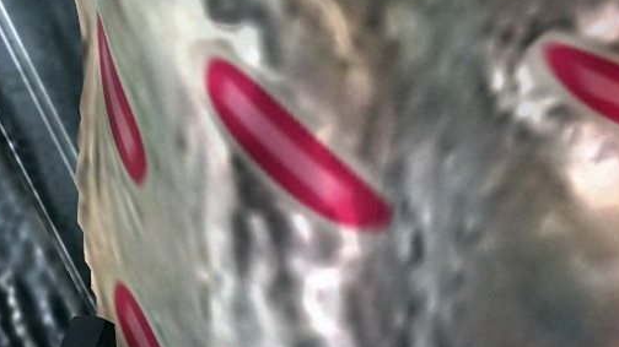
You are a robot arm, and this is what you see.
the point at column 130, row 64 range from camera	12.8 centimetres.
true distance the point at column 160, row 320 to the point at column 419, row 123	4.7 centimetres.
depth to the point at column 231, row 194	12.4 centimetres.
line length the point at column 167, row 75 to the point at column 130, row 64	0.7 centimetres.
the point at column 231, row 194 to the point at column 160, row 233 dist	1.7 centimetres.
